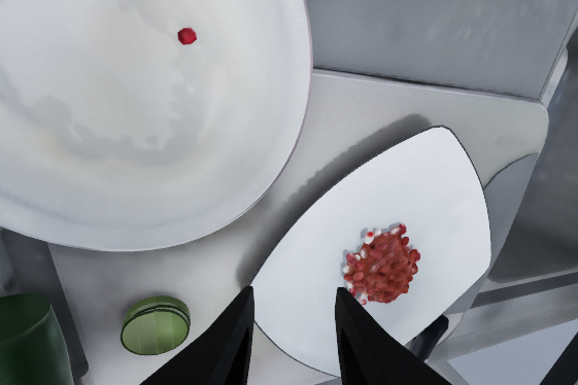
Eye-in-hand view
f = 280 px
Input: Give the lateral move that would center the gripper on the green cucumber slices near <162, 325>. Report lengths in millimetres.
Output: Left: 77 mm.
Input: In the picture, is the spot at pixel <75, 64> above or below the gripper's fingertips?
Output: Above.
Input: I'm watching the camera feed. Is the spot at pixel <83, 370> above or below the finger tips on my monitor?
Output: Below.
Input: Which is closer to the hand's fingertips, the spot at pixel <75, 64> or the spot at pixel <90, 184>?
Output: The spot at pixel <90, 184>.
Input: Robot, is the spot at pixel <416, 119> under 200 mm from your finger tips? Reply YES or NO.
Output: YES.
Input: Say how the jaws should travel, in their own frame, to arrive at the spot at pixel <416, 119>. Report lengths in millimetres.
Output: Right: 79 mm; up: 49 mm; forward: 108 mm.
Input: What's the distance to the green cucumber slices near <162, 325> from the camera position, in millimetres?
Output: 161 mm.
